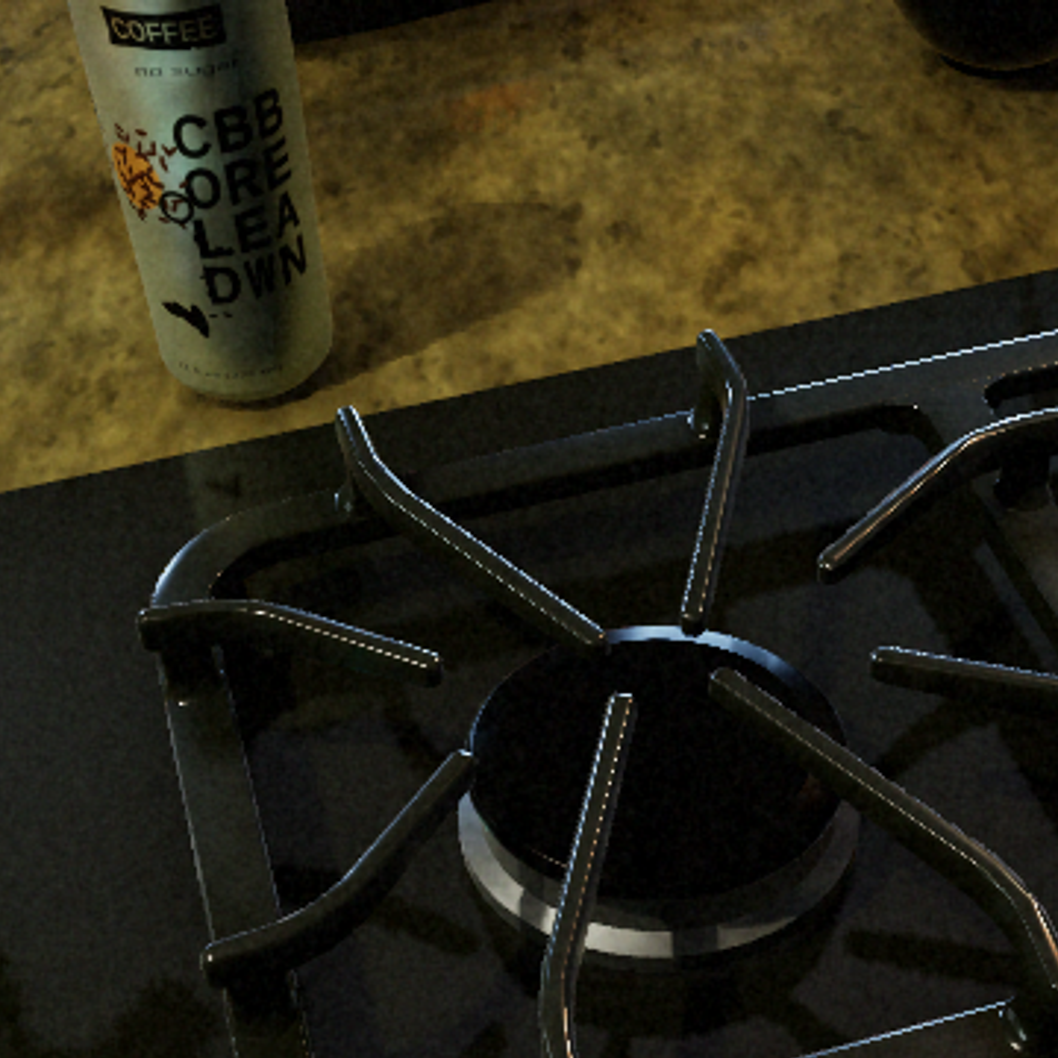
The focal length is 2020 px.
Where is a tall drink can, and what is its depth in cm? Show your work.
Location: (227, 139)
Edges: (121, 207), (310, 175)
Size in the image = √((310 − 121)² + (207 − 175)²) = 192 px
True size ≈ 5.5 cm
Depth = focal length × true size / size in the image = 2020 × 5.5 / 192 = 57.9 cm
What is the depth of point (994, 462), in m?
0.51
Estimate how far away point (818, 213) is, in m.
0.69
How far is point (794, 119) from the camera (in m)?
0.73
